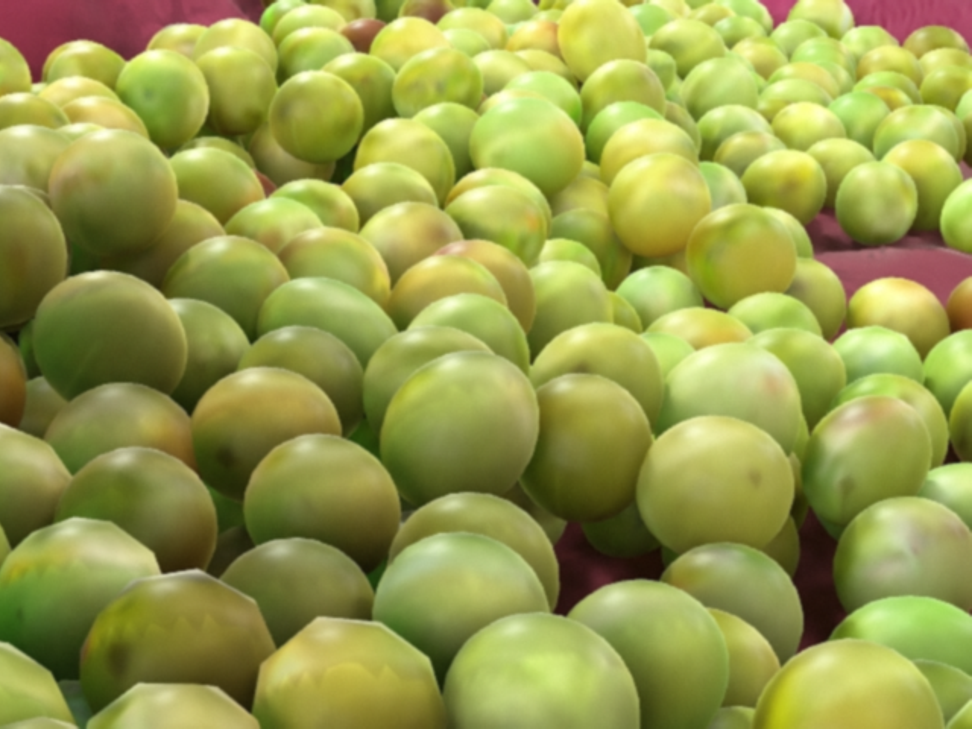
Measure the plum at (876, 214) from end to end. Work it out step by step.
True size: about 3.2 cm
Edges: (876, 160), (876, 245)
Apparent size = 245 - 160 = 85 px
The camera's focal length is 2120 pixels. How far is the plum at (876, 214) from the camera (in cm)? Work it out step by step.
Distance = focal length * true size / apparent size = 2120 * 3.2 / 85 = 79.8 cm
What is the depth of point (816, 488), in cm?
51.9
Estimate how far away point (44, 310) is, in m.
0.481
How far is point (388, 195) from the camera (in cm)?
66.5
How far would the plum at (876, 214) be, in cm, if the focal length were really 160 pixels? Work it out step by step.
Distance = focal length * true size / apparent size = 160 * 3.2 / 85 = 6.0 cm
